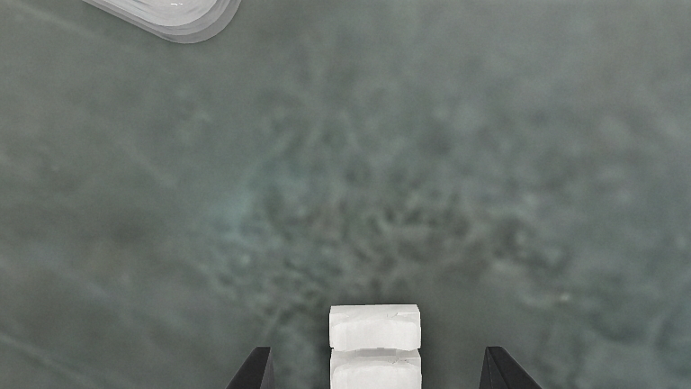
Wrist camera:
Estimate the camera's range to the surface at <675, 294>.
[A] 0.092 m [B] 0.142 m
B
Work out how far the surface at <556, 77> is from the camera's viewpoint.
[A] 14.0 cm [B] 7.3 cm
A
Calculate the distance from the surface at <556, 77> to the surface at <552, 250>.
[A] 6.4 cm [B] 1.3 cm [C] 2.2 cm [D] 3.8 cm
D
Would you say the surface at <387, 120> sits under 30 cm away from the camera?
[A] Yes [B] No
A
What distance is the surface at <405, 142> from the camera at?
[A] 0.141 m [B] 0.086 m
A
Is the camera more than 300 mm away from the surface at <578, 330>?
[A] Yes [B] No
B
